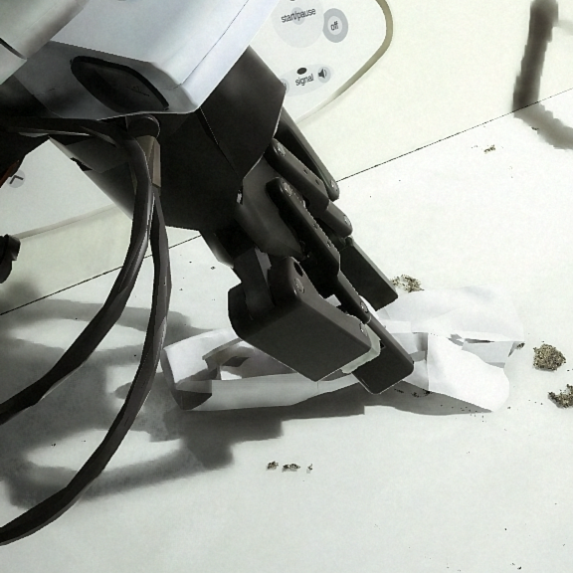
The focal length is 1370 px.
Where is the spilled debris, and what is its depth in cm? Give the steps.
Location: (550, 353)
Opposite edges: (535, 354), (565, 359)
Size in the image = sqrt((565 - 535)^2 + (359 - 354)^2) = 30 px
Physical size ≈ 1.4 cm
Distance from the camera = focal length * physical size / size in the image = 1370 * 1.4 / 30 = 63.9 cm
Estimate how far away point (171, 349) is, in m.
0.562
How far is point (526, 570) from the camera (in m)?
0.499
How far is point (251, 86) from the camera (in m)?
0.472
